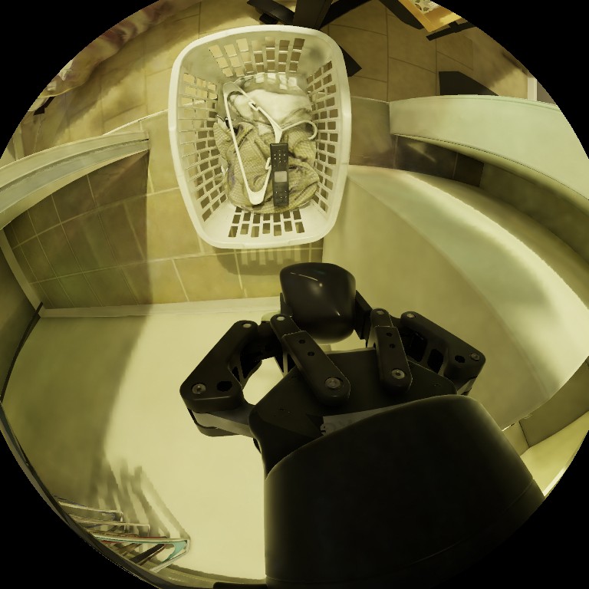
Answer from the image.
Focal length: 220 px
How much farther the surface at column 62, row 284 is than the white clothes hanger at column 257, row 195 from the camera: twenty-four centimetres.
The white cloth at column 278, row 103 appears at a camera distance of forty-eight centimetres.
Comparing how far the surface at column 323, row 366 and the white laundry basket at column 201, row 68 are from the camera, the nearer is the surface at column 323, row 366.
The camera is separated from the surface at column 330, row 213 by fifty-six centimetres.
